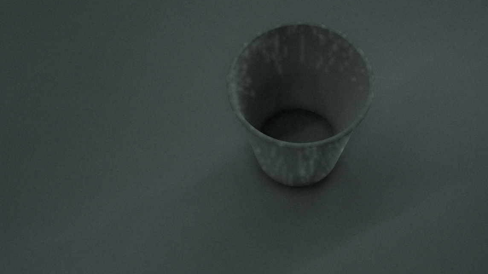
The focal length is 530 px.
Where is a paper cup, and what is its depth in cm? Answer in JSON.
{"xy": [304, 96], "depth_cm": 32.9}
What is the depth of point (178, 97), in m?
0.35
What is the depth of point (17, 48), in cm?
37.5
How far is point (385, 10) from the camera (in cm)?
38.1
